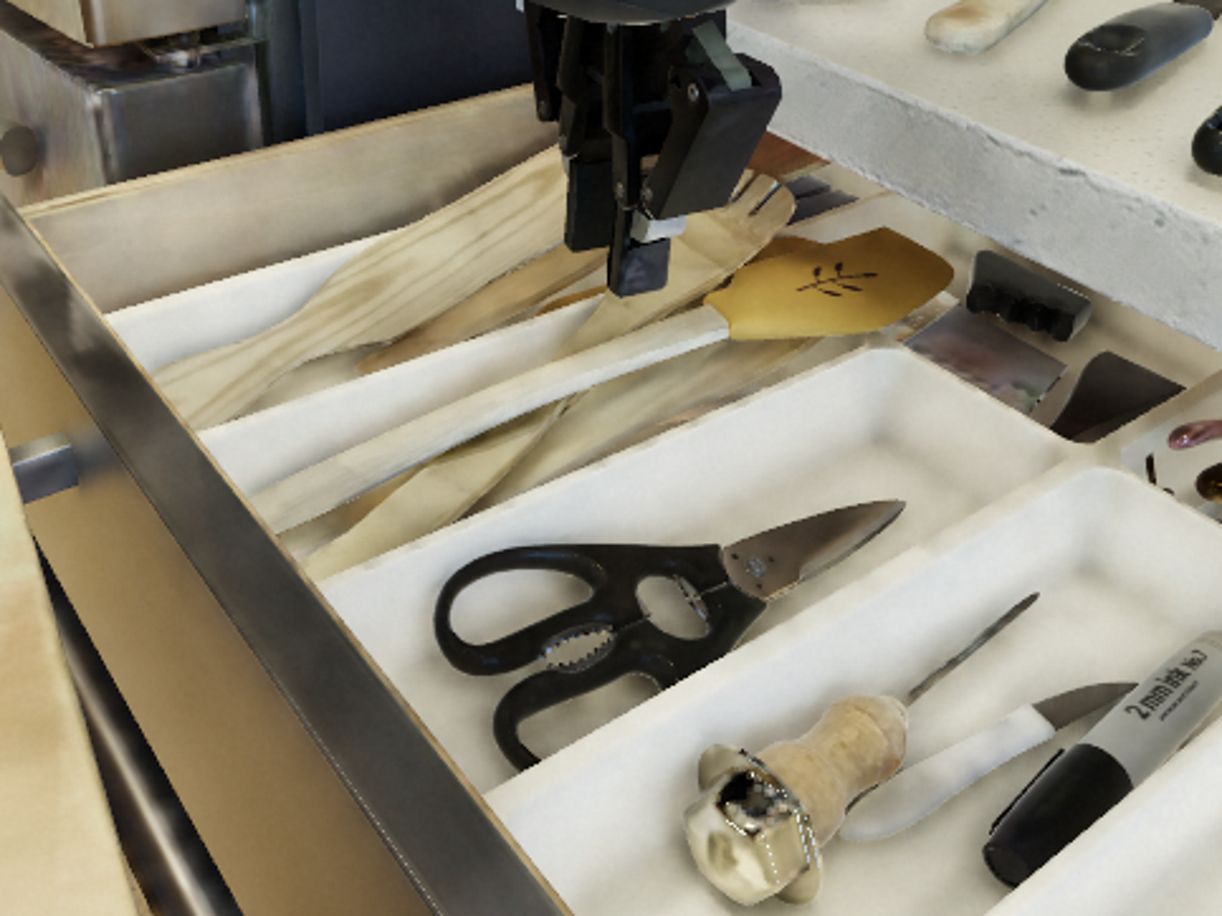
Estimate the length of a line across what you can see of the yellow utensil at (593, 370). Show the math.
Real size ≈ 28.1 cm
Edges: (306, 468), (936, 255)
Apparent size = √((936 − 306)² + (468 − 255)²) = 665 px
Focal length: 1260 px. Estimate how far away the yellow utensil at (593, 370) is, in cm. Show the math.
Depth = focal length × real size ÷ apparent size = 1260 × 28.1 ÷ 665 = 53.2 cm
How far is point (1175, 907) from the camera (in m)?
0.355
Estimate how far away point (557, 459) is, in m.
0.482
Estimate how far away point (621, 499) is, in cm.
45.6
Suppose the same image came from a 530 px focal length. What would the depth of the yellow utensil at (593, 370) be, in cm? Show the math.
Depth = focal length × real size ÷ apparent size = 530 × 28.1 ÷ 665 = 22.4 cm
